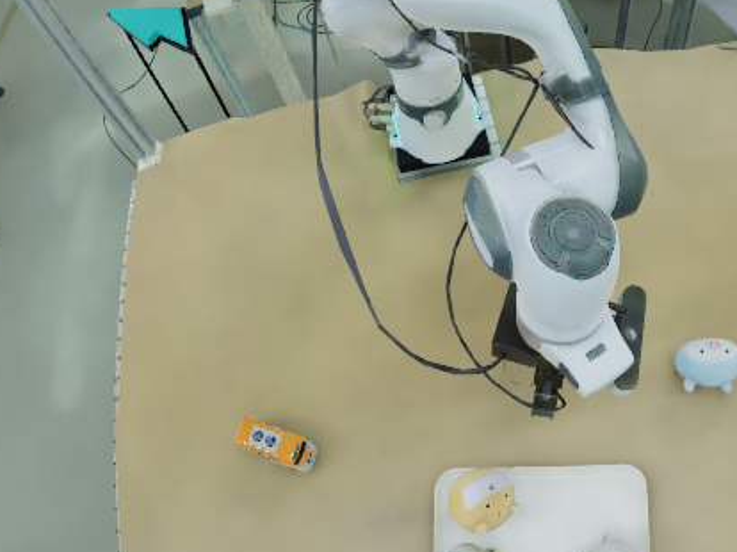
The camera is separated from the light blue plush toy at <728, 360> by 0.757m.
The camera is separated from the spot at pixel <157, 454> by 0.987m.
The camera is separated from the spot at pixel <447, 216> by 1.054m.
